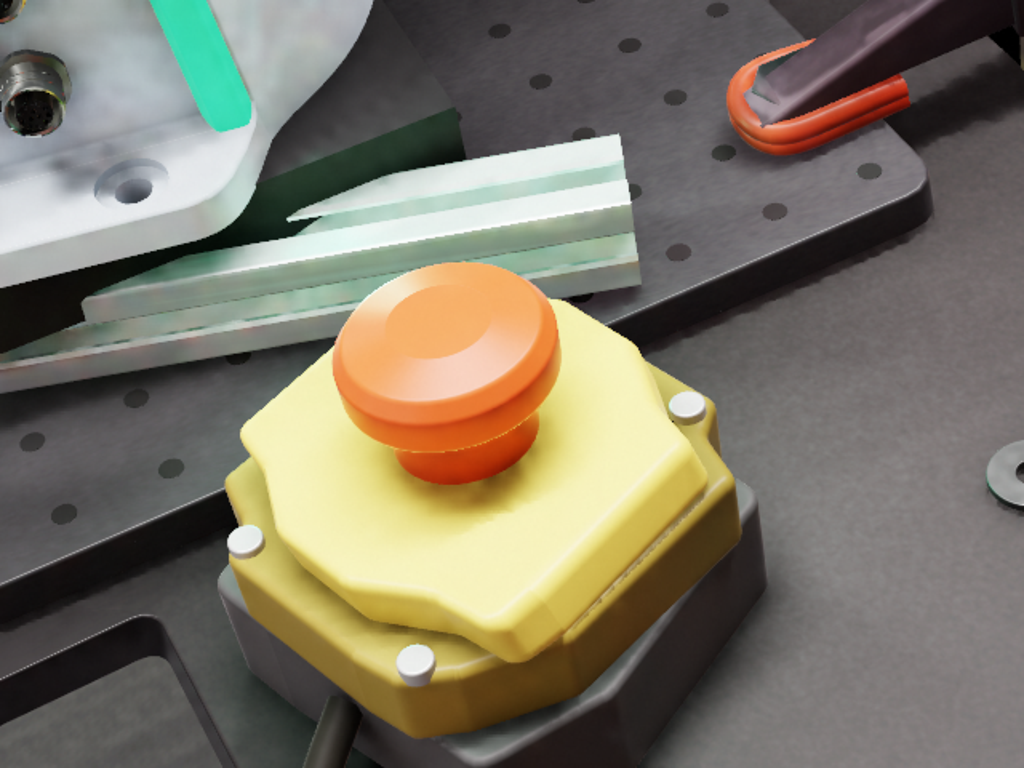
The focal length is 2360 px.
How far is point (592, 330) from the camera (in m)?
0.467
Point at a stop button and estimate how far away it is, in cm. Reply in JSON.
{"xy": [402, 573], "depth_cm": 43.1}
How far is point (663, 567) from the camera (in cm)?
44.7
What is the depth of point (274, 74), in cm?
53.6
